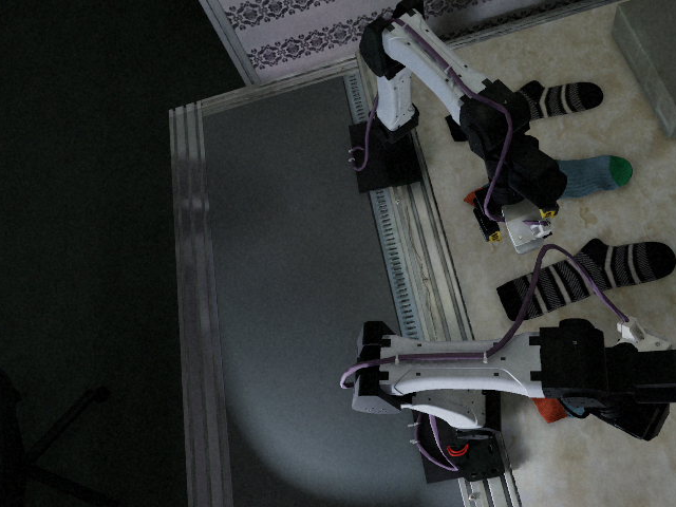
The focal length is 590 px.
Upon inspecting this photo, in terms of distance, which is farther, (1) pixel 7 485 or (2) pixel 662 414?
(1) pixel 7 485

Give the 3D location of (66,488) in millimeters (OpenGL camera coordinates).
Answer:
(-870, -751, -1899)

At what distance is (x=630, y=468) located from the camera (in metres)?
0.971

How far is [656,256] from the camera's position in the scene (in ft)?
3.603

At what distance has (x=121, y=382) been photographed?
213.0 cm

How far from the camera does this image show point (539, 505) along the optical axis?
3.216ft

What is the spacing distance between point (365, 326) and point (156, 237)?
5.965ft

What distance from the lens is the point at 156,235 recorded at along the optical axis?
7.752 ft

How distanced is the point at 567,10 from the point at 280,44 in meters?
0.691

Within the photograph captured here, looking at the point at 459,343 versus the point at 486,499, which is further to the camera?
the point at 486,499

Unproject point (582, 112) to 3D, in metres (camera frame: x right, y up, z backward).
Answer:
(0.525, 0.303, -1.262)

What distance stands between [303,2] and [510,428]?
3.254ft

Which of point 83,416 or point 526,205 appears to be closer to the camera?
point 526,205

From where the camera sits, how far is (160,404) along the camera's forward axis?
6.766 ft

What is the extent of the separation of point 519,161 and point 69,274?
2.078 metres

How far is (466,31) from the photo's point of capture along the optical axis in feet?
4.851

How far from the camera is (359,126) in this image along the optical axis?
53.92 inches
